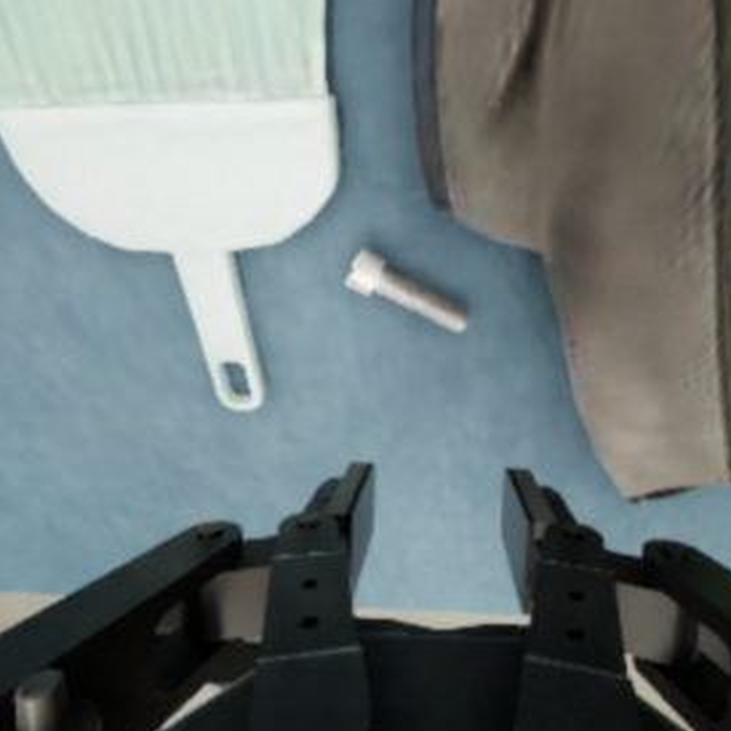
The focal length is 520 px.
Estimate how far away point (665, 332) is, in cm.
17.6
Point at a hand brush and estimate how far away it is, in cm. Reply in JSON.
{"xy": [158, 4], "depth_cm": 15.5}
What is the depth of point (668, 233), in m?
0.159
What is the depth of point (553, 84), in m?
0.147
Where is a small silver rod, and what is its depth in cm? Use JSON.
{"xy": [430, 305], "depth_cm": 19.9}
